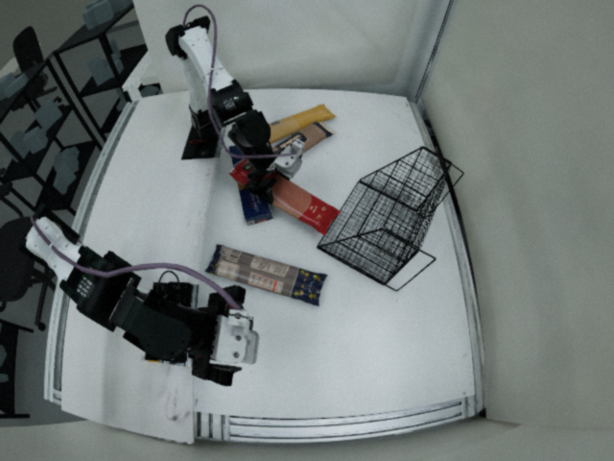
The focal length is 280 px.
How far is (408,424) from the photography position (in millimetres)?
545

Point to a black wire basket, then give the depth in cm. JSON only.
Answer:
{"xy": [389, 233], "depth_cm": 49.9}

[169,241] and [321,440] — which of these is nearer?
[321,440]

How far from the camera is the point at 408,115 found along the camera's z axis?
995 mm

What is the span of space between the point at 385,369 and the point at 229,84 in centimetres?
72.6

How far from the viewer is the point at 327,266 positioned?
0.71 metres

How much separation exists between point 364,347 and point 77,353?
2.526 feet

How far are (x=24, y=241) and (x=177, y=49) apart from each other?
539 mm

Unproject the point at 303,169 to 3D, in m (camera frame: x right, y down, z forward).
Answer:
(-0.010, -0.184, 0.844)

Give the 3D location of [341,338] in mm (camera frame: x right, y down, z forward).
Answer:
(79, 252, 628)

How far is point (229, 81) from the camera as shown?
53.4 cm

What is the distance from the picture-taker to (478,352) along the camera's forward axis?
0.62m

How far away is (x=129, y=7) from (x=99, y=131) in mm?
984

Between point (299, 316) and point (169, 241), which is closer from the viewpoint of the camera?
point (299, 316)

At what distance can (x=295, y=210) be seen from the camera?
691 mm

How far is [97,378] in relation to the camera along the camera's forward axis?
526 millimetres

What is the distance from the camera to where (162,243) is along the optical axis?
711mm

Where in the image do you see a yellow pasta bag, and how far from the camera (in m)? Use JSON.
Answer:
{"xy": [292, 121], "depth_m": 0.894}

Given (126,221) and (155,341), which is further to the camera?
(126,221)
